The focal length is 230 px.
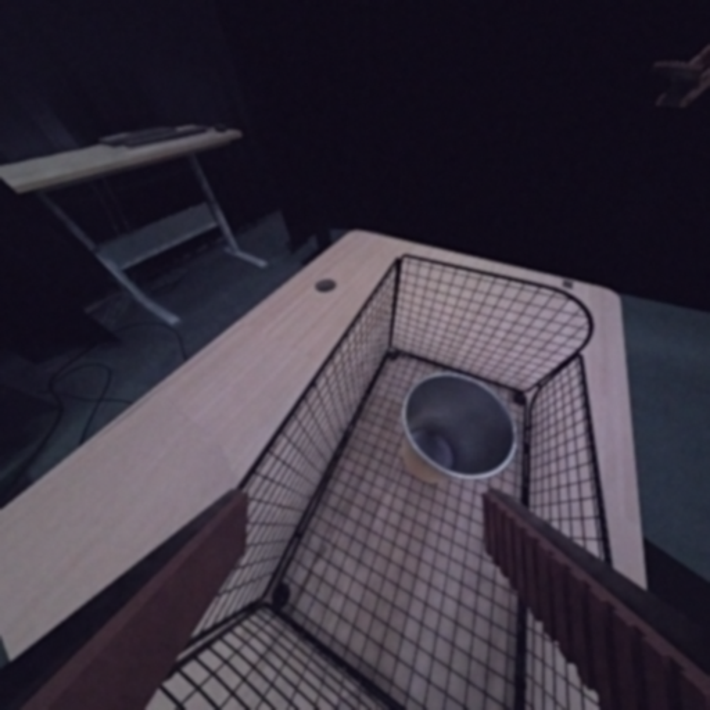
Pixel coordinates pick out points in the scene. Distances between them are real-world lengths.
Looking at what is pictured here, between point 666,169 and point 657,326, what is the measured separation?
0.853 metres

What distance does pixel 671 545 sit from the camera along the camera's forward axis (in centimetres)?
69.3

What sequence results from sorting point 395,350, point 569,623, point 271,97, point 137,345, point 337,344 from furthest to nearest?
point 137,345, point 271,97, point 395,350, point 337,344, point 569,623

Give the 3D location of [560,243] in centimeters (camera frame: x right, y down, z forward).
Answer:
(95.4, -51.7, 105.0)

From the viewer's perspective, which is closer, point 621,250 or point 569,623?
point 569,623

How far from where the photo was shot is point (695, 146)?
0.720 m

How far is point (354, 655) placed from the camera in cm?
17.9

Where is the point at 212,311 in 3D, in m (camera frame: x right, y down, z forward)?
(-0.919, -0.282, 1.464)

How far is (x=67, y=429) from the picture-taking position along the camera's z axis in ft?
3.350

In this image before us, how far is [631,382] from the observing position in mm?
1025

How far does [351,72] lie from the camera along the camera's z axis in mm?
1082

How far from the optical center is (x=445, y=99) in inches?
37.24

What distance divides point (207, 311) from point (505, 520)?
69.02 inches

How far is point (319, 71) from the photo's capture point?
117.7 centimetres

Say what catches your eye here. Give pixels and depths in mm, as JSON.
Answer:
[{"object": "black wire basket", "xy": [279, 603], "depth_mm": 203}]

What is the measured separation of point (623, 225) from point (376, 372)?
1317 mm

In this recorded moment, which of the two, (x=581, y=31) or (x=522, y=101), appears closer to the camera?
(x=581, y=31)

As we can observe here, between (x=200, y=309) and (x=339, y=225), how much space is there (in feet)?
3.848
